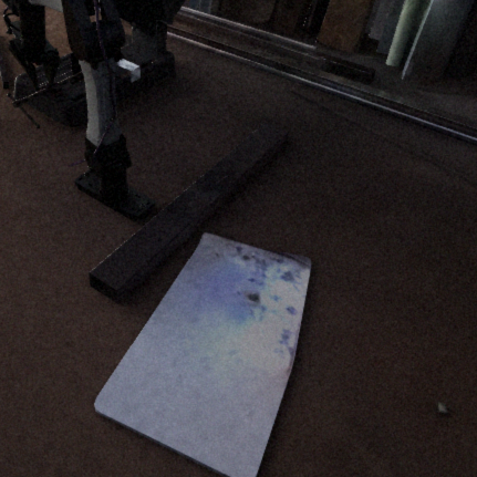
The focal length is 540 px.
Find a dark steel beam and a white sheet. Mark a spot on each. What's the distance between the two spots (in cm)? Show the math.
Dark steel beam: pixel (267, 138), depth ≈ 140.1 cm
White sheet: pixel (163, 393), depth ≈ 88.2 cm
Offset across the image ≈ 51.5 cm
Depth offset = 140.1 − 88.2 = 51.9 cm
Distance = √(offset across the image² + depth offset²) = √(51.5² + 51.9²) = 73.1 cm
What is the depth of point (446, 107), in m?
1.615
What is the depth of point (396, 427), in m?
0.853
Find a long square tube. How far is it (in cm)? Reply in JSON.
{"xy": [358, 72], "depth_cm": 171.8}
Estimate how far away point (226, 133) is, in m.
1.490
